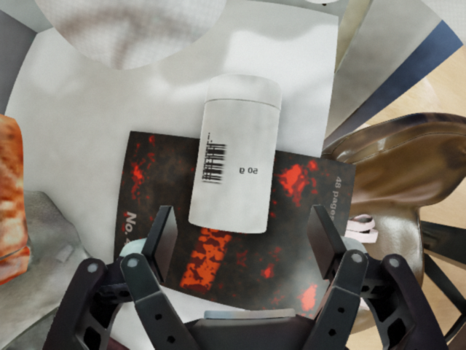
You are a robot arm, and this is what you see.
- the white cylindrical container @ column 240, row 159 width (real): 0.053 metres.
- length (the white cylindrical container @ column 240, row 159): 0.110 metres.
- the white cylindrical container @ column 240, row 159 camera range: 0.145 metres.
